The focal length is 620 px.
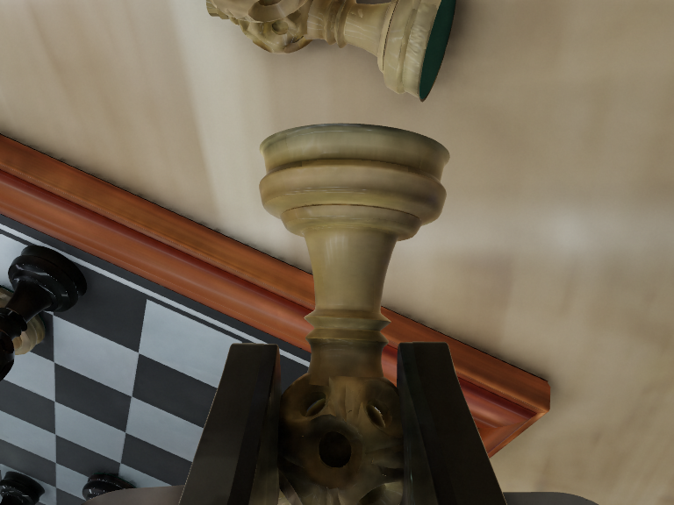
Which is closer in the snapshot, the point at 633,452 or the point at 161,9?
the point at 161,9

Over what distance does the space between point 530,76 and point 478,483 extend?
0.127 meters

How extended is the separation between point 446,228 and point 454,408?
13.3cm

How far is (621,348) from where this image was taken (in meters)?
0.214

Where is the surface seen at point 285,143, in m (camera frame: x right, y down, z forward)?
(-0.007, -0.015, 0.085)

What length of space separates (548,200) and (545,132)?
0.075ft

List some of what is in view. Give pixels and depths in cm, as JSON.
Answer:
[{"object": "dark pawn", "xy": [53, 280], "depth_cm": 22.9}]

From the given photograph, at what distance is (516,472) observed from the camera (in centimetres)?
28.2

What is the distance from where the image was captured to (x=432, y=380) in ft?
0.254

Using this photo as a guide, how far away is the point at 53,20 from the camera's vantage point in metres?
0.189

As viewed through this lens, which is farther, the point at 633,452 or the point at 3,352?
the point at 633,452

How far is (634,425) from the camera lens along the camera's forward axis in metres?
0.239

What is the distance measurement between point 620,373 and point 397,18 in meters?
0.156

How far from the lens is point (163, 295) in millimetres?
232

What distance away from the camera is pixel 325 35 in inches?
5.90

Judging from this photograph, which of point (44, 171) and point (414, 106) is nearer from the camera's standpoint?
point (414, 106)

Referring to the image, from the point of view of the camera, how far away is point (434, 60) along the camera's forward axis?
0.491 ft

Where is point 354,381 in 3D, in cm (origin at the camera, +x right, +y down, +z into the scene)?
(0.2, 1.7, 8.4)
